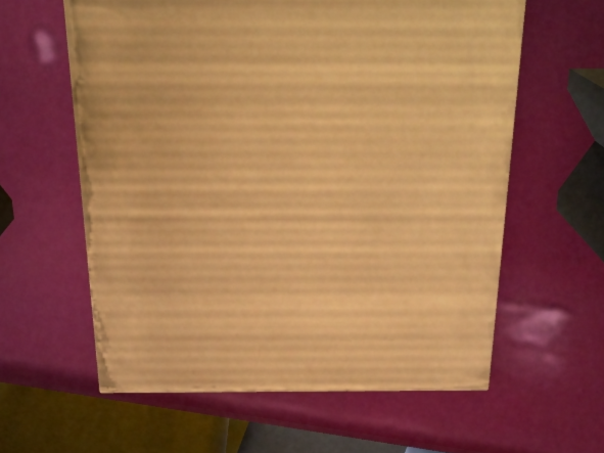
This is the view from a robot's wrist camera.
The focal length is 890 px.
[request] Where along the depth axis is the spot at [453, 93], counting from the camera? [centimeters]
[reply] 13.0
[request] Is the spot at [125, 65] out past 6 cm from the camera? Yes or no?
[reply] Yes
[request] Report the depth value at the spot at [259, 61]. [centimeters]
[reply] 12.8
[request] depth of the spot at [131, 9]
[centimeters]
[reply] 12.5
